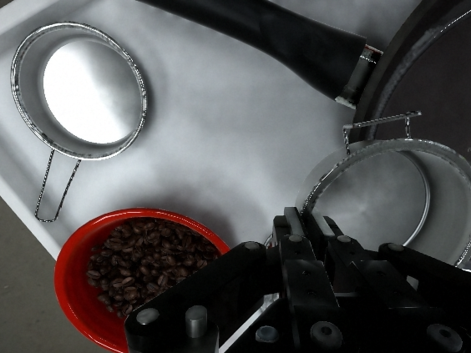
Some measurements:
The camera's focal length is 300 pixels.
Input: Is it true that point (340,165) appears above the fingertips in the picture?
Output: yes
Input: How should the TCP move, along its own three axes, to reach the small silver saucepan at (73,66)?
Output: 16.6 cm to the left, then 8.8 cm up, then 10.8 cm forward
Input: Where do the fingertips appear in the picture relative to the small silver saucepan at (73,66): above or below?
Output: below
